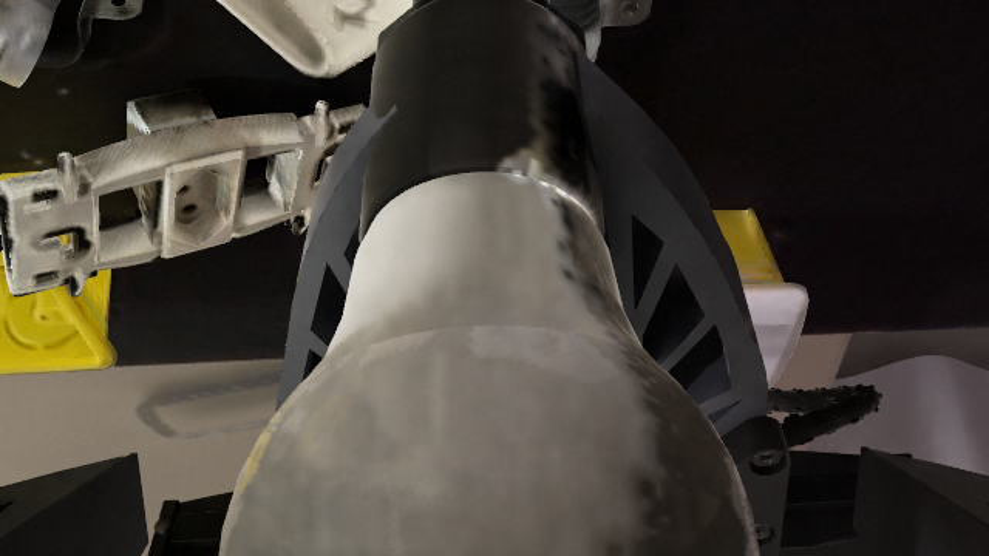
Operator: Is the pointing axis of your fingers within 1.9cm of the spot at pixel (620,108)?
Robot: no
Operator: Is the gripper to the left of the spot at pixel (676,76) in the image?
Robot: yes
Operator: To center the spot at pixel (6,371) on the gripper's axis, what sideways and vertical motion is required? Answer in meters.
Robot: Go 0.17m left and 0.09m down.
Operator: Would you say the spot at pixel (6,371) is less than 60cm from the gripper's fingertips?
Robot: yes
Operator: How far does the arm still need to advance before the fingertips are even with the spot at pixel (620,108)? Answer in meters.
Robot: 0.04m forward.
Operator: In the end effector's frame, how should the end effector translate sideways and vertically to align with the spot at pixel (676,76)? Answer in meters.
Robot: Move 0.06m right and 0.02m up.
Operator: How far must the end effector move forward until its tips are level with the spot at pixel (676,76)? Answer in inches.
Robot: Something like 9in.
